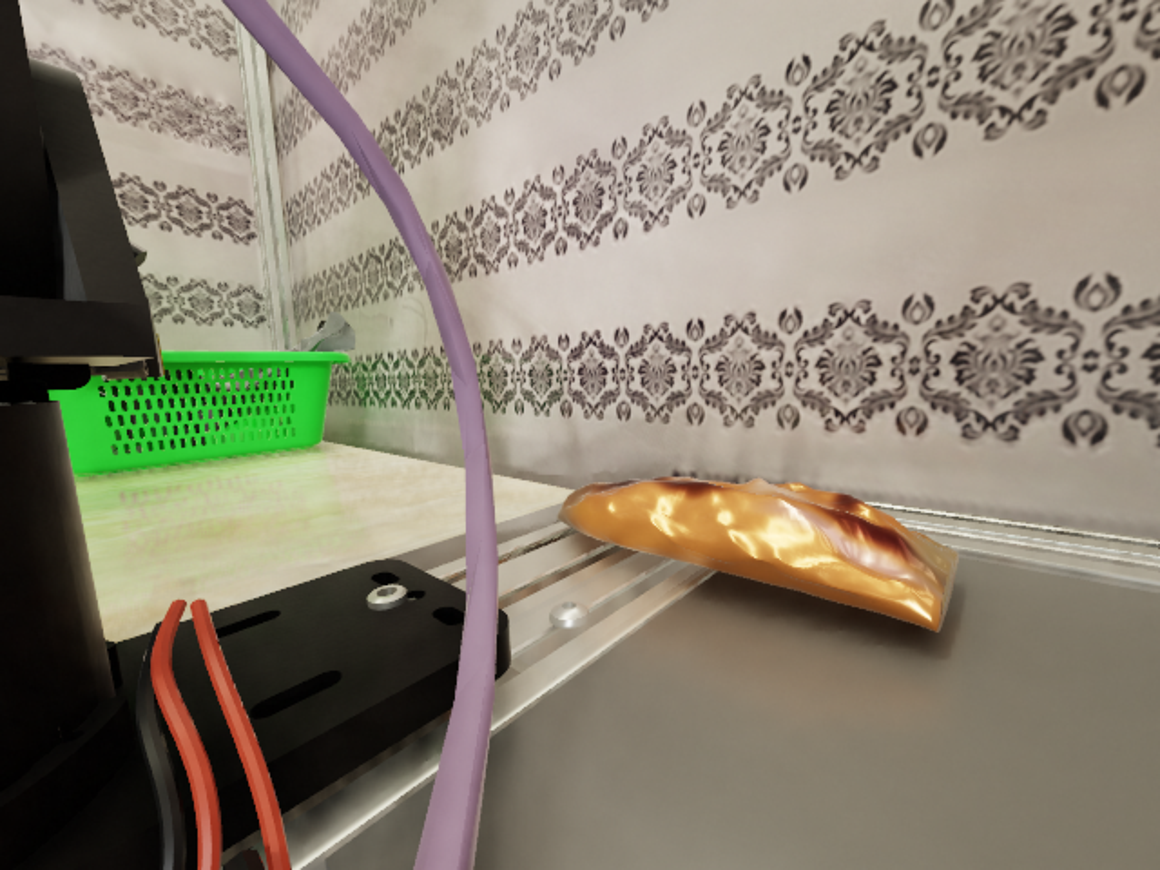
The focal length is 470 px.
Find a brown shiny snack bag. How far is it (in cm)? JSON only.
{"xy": [773, 519], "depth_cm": 14.8}
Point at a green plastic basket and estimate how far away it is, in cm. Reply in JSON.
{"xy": [91, 432], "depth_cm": 38.2}
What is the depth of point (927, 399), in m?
0.233
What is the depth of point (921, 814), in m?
0.080
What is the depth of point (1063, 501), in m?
0.204
